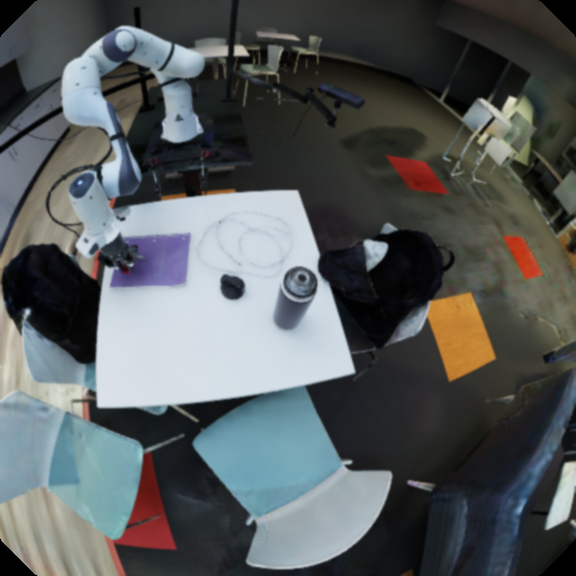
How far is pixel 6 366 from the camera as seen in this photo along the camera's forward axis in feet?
3.388

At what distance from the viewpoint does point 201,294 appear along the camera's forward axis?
0.768 m

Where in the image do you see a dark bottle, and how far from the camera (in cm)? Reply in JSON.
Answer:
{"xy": [285, 309], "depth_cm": 63.3}

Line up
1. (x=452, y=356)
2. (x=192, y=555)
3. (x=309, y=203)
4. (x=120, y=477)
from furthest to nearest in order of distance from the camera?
(x=309, y=203) > (x=452, y=356) > (x=192, y=555) > (x=120, y=477)

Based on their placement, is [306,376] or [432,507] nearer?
[306,376]

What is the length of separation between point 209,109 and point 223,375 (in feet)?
4.361

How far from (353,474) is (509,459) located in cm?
78.7

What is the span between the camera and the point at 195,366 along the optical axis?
663 millimetres

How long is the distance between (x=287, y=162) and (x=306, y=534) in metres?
2.597

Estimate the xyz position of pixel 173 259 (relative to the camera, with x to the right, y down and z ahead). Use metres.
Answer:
(-0.372, -0.093, 0.799)

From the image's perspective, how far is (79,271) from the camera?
74.8 centimetres

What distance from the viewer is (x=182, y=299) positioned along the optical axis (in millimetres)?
749

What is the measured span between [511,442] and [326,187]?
2293 millimetres

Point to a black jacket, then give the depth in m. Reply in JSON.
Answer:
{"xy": [72, 317], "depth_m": 0.698}

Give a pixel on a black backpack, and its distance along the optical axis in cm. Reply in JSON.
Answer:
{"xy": [412, 254], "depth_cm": 89.6}

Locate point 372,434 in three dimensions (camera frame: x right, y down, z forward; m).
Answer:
(0.487, 0.841, 1.294)

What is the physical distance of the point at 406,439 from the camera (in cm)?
129.4

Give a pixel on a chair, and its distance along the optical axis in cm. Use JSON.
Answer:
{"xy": [284, 428], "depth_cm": 84.3}

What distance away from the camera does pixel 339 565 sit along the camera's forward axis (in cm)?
87.2

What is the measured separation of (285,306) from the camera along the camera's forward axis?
62.0 cm

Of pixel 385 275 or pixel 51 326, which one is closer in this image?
pixel 51 326
